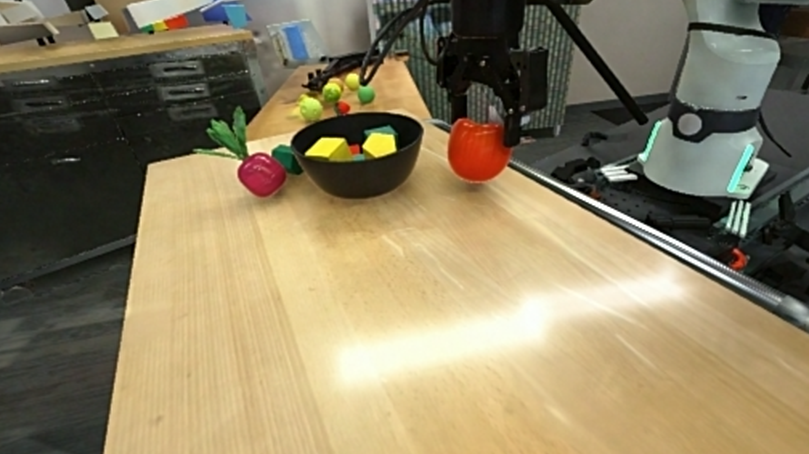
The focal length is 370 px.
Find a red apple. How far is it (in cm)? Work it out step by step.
Location: (471, 145)
Endpoints: (447, 147), (510, 157)
Size in pixels = √((510 − 447)² + (157 − 147)²) = 64 px
Actual size ≈ 7.3 cm
Distance from the camera = focal length × actual size ÷ size in pixels = 370 × 7.3 ÷ 64 = 42.2 cm
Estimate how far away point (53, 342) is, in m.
1.38
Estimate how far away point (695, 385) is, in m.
0.24
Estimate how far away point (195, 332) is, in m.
0.30
